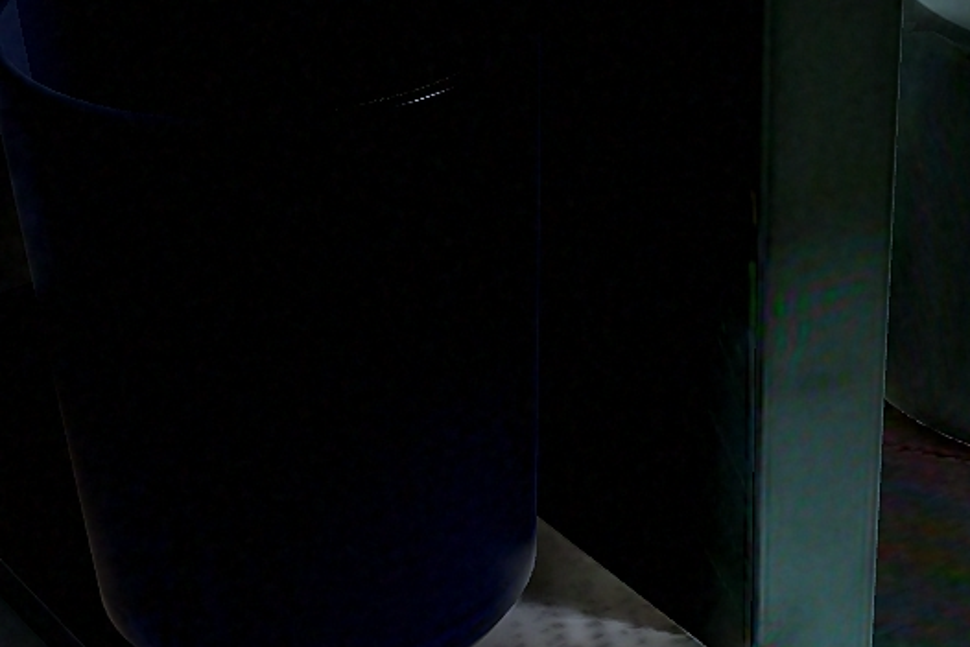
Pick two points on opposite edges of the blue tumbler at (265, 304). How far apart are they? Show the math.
Physical span ≈ 5.4 cm
Edge pixels: (36, 304), (539, 304)
Span in pixels = 539 − 36 = 503 px
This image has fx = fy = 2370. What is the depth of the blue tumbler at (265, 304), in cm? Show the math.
Distance = focal length × physical span ÷ span in pixels = 2370 × 5.4 ÷ 503 = 25.4 cm
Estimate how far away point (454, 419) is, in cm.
25.9
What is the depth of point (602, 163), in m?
0.283
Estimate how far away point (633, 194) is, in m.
0.277
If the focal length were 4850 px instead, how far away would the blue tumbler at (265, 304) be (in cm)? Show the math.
Distance = focal length × physical span ÷ span in pixels = 4850 × 5.4 ÷ 503 = 52.1 cm
